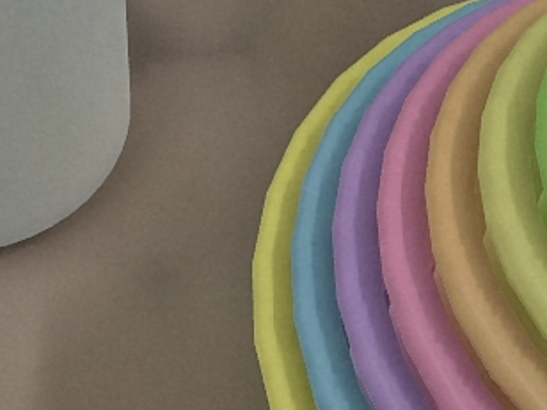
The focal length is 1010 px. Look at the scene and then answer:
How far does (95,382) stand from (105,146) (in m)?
0.033

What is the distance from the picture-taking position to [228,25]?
16.7 centimetres

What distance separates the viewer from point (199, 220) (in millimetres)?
147

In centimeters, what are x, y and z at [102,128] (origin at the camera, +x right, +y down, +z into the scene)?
(-2.3, -1.0, 13.5)

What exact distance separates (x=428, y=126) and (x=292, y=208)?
1.6cm

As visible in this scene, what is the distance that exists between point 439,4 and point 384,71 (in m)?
0.073

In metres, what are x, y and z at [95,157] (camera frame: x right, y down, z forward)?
(-0.025, -0.007, 0.138)

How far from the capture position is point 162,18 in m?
0.167

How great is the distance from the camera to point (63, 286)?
0.139 m

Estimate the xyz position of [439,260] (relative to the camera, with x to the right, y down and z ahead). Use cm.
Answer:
(1.3, 0.4, 8.1)

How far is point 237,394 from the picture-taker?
0.438 ft

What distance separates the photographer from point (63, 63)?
0.381 ft

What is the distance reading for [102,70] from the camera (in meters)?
0.126

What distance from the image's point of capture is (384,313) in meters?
0.087

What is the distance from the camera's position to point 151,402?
13.2cm

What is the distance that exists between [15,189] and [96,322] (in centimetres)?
2.2
